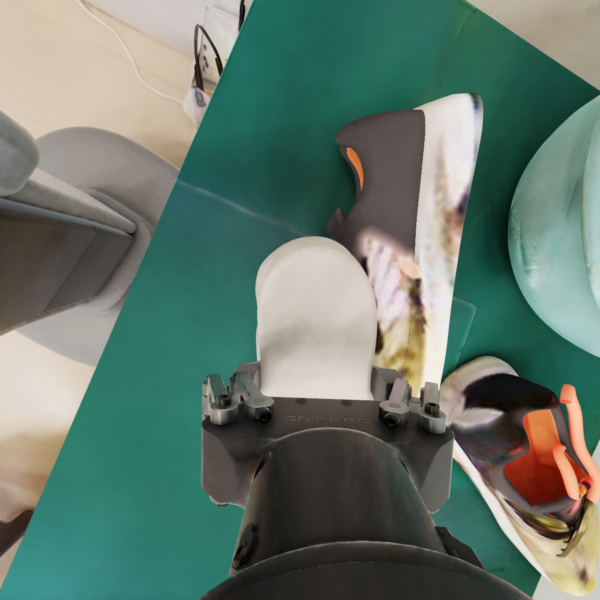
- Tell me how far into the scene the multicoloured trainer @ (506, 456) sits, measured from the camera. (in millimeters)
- Close to 284 millimeters.
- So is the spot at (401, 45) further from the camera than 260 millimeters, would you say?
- Yes.
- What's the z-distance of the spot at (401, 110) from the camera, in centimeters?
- 23.7 centimeters.
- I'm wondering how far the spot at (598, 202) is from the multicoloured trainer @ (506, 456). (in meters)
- I'd say 0.225 meters.
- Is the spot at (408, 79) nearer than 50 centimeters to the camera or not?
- Yes.
